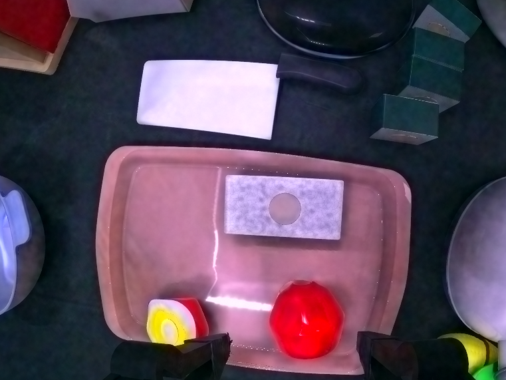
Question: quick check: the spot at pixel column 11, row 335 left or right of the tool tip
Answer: left

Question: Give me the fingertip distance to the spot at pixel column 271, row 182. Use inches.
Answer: 3.8

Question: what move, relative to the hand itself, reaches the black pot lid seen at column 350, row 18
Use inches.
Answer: 1.5 right, 8.2 up, 0.5 forward

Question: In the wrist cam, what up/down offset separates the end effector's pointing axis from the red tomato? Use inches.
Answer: 0.2 up

